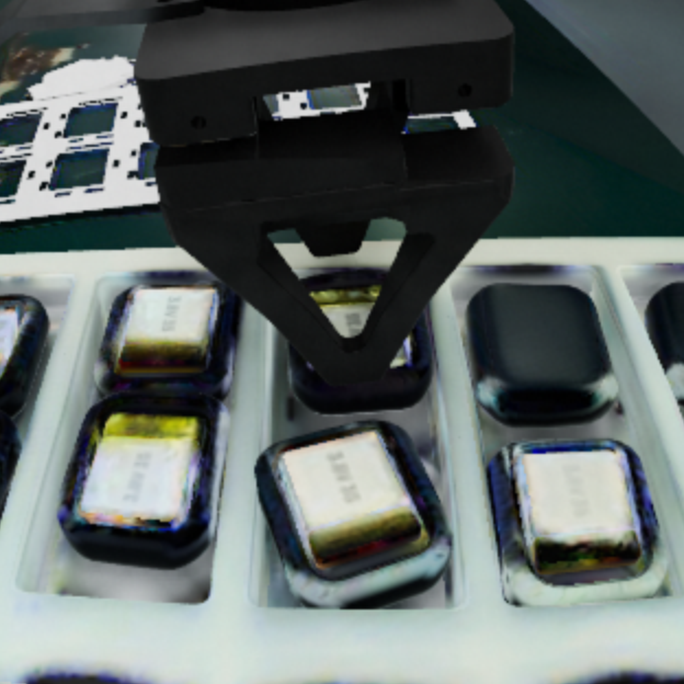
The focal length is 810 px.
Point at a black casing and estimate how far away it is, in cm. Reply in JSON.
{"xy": [347, 489], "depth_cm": 18.7}
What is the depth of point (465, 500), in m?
0.185
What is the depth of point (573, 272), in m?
0.248
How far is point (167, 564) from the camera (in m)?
0.183
